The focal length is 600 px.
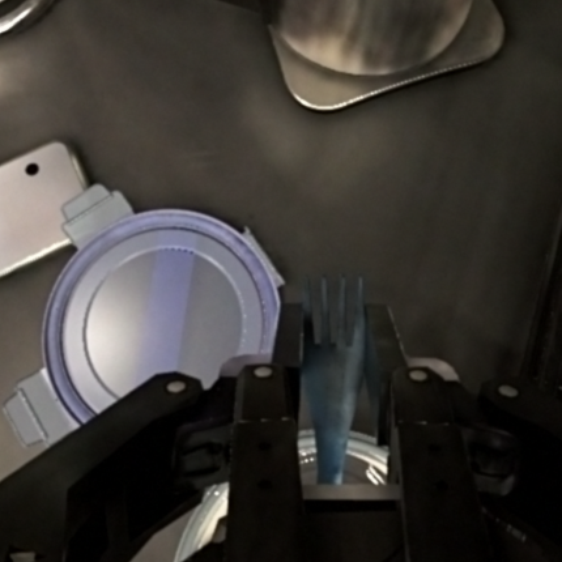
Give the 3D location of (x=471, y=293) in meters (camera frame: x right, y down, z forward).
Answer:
(0.125, 0.003, 0.390)

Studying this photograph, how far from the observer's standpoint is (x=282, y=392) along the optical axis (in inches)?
5.19

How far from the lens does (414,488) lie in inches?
3.99

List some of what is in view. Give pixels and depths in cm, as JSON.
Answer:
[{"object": "blue fork", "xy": [337, 386], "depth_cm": 18.7}]

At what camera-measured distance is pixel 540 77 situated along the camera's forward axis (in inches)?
15.92

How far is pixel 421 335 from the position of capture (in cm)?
38.9

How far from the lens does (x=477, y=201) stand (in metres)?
0.40

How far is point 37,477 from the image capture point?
0.11 meters

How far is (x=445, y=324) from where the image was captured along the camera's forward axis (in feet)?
1.28

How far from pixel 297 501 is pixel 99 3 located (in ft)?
1.42

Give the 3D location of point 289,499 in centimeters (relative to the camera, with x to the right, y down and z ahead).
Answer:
(0.2, 3.1, 9.9)

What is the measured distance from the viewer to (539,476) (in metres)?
0.14
